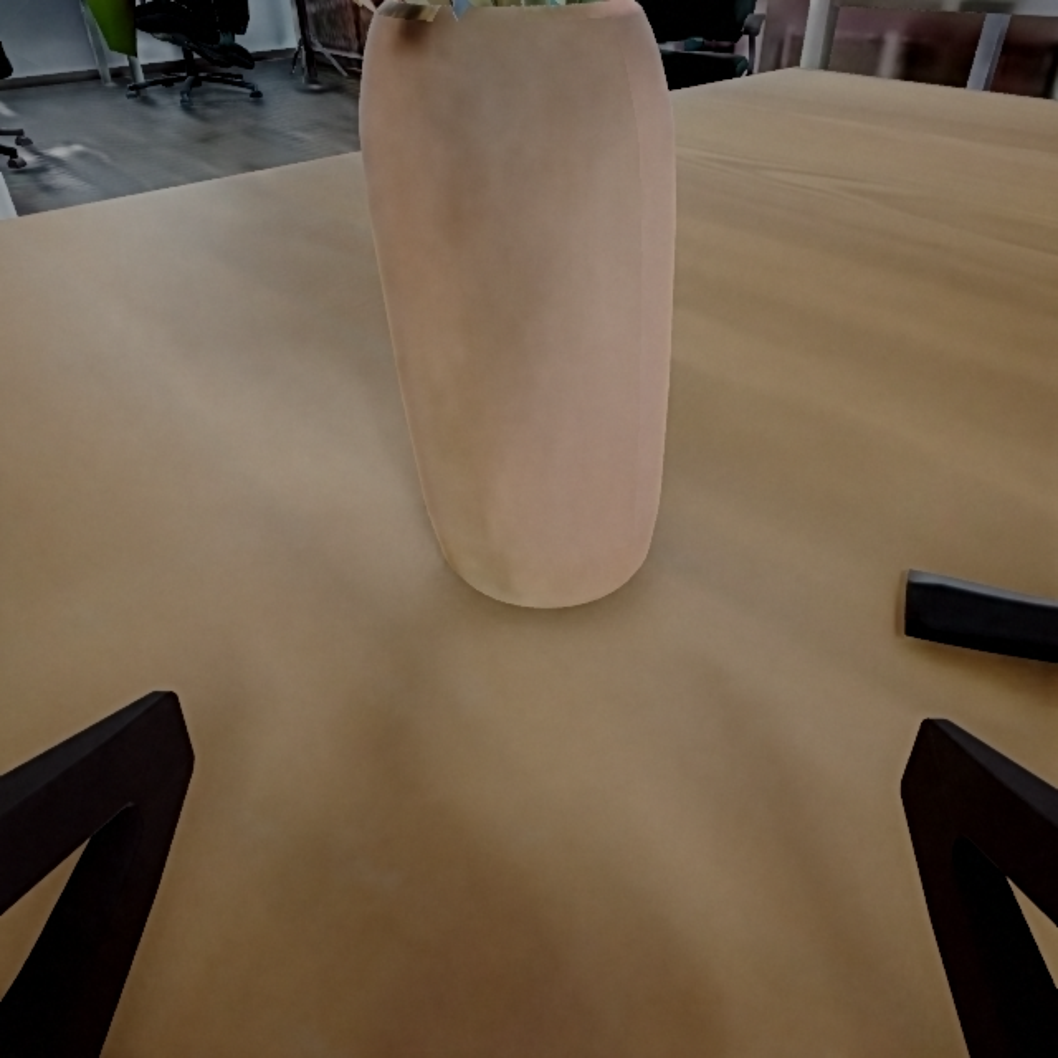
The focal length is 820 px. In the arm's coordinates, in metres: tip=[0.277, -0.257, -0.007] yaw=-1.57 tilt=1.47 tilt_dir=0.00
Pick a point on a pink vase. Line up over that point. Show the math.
Pink vase: pixel (475, 108)
Where the gripper would land: (543, 894)
Gap right in the picture ≈ -0.012 m
Gap up in the picture ≈ 0.064 m
Picture right, in the arm's axes = (cos(yaw), sin(yaw)) = (cos(-1.57), sin(-1.57)) = (0.001, -1.000)
Picture up, in the arm's axes = (-sin(yaw), cos(yaw)) = (1.000, 0.001)
Move = gap right × picture right + gap up × picture up = -0.012 × (0.001, -1.000) + 0.064 × (1.000, 0.001) = (0.064, 0.012) m
Target = tip + move = (0.277, -0.257) + (0.064, 0.012) = (0.341, -0.245) m
Distance to move = √(0.064² + 0.012²) = 0.065 m
Lined up before moving (within 0.02 m)? 0.065 ≥ 0.02, so no
